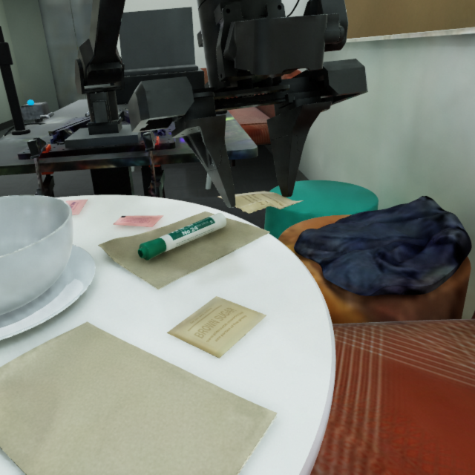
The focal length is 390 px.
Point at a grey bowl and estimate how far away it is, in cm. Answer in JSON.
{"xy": [18, 251], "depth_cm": 29.6}
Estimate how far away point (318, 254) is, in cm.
92.9
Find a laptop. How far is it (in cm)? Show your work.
Location: (139, 33)
Opposite edges: (120, 44), (193, 38)
Apparent span = √((193 − 120)² + (44 − 38)²) = 73 px
Actual span ≈ 30.9 cm
Depth = focal length × actual span ÷ apparent span = 390 × 30.9 ÷ 73 = 165.1 cm
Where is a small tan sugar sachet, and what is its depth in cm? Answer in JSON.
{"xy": [261, 202], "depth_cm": 30.9}
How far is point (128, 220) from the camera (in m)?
0.518
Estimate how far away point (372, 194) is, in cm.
143.4
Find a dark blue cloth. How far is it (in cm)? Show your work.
Location: (375, 239)
Opposite edges: (322, 271), (467, 233)
Apparent span = √((467 − 322)² + (271 − 233)²) = 150 px
Actual span ≈ 32.6 cm
Depth = focal length × actual span ÷ apparent span = 390 × 32.6 ÷ 150 = 84.8 cm
